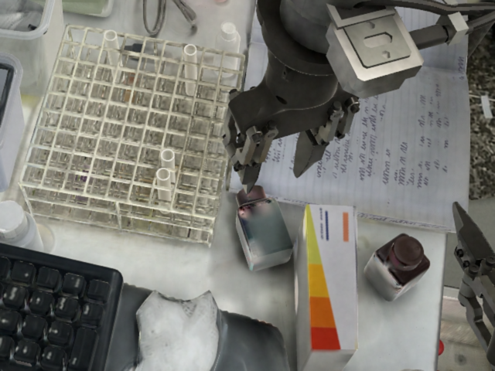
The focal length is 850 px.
At what distance from the camera does the square bottle at column 257, row 229 appear?
It's roughly 74.9 cm from the lens.
Which would the camera see as farther away: the test tube at column 163, row 173 or the white gauze at column 192, row 349?
The test tube is more distant.
Quick one: is the square bottle at column 257, row 229 under 10 cm wide?
Yep.
Tell me the distance between the camera and the cream test tube rack at column 143, row 117.
Depth: 83.0 cm.
